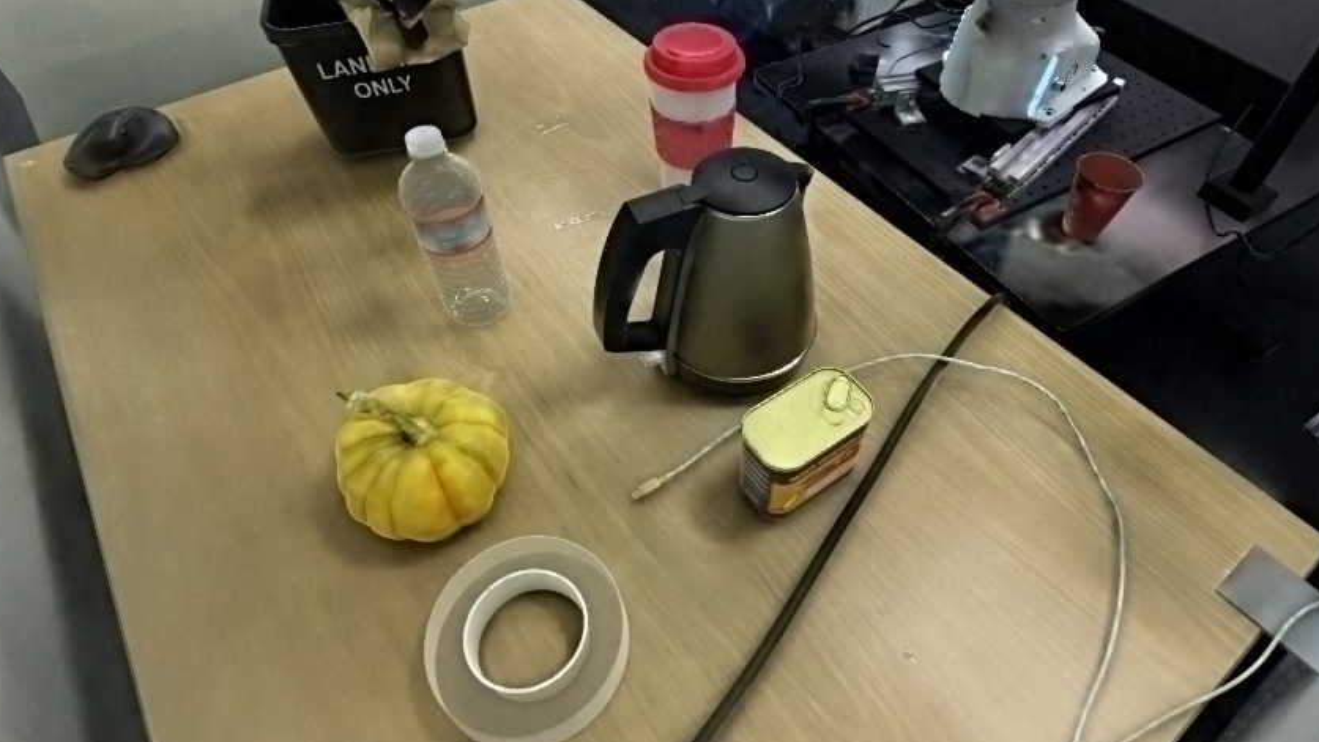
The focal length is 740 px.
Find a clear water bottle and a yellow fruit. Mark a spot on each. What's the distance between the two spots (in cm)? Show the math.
Clear water bottle: pixel (475, 259), depth ~ 63.4 cm
Yellow fruit: pixel (390, 449), depth ~ 53.2 cm
Offset across the image ~ 14.9 cm
Depth offset = 63.4 - 53.2 = 10.2 cm
Distance = sqrt(offset across the image**2 + depth offset**2) = sqrt(14.9**2 + 10.2**2) = 18.1 cm
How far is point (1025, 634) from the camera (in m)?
0.514
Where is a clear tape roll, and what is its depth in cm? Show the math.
Location: (483, 706)
Edges: (457, 572), (598, 713)
Size in pixels = sqrt((598 - 457)**2 + (713 - 572)**2) = 199 px
True size ~ 13.5 cm
Depth = focal length * true size / size in pixels = 740 * 13.5 / 199 = 50.2 cm
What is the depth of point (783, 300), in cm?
57.4
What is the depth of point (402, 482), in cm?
51.7
